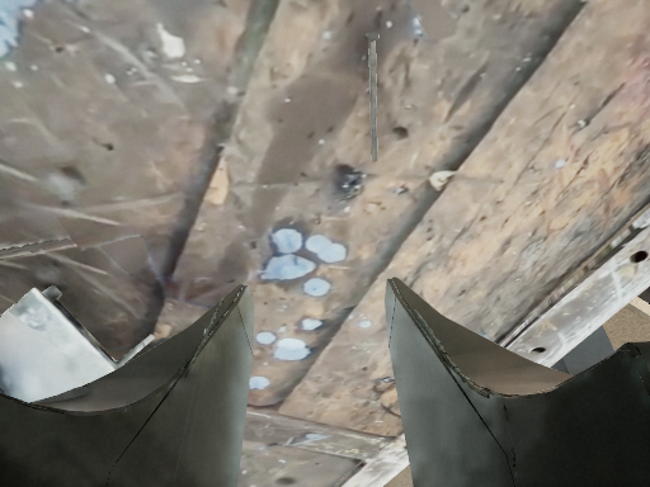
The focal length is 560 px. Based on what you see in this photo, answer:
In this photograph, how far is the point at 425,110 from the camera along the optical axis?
6.83 inches

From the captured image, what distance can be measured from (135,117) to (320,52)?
6.1 centimetres

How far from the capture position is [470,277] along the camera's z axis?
0.226 meters

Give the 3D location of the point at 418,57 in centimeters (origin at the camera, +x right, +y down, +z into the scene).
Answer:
(2.7, -5.4, 16.1)

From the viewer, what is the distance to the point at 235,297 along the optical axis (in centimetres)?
13.3

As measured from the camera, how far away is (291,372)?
0.273m

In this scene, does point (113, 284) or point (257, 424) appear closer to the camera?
point (113, 284)

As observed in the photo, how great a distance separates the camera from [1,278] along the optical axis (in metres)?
0.222

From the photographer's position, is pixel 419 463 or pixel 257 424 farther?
pixel 257 424

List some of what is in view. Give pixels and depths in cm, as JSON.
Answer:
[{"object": "nail", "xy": [373, 91], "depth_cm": 16.5}]

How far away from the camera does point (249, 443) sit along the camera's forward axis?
0.327 m

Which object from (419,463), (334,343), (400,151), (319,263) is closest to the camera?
(419,463)

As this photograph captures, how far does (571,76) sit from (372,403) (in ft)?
0.633

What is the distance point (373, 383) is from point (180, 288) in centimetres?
11.2

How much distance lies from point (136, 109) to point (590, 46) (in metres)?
0.135

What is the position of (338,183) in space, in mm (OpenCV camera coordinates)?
(5, -21, 193)

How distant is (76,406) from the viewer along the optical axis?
2.71 inches

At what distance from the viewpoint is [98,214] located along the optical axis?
0.200 meters
